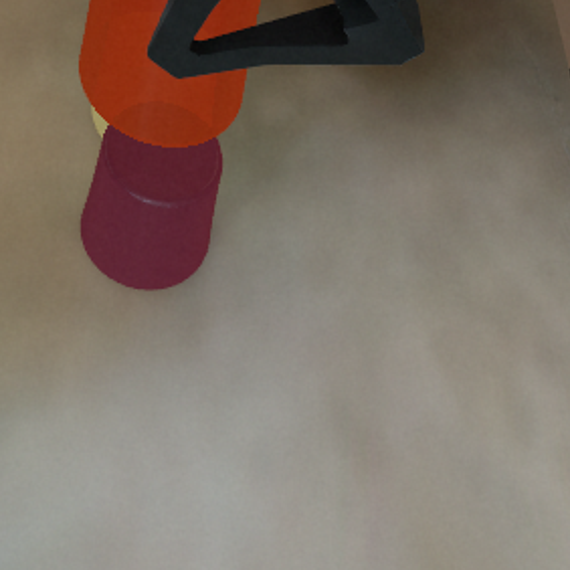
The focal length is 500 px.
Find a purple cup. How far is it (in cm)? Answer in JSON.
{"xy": [154, 203], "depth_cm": 22.4}
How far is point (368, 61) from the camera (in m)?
0.14
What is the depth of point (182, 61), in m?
0.16
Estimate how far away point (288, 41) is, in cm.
14.8
